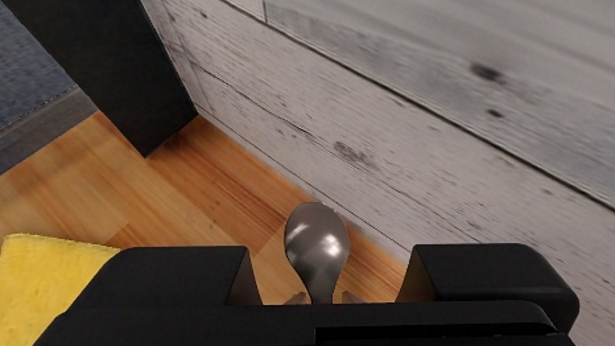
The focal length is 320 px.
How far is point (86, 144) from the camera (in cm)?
22.1
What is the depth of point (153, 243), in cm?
18.7
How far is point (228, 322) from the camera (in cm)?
3.6
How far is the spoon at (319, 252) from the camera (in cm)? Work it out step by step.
Actual size ≈ 3.0 cm
Endpoints: (285, 252), (349, 252)
Size in pixels = 349 - 285 = 64 px
Distance from the camera = focal length × actual size / size in pixels = 320 × 3.0 / 64 = 15.0 cm
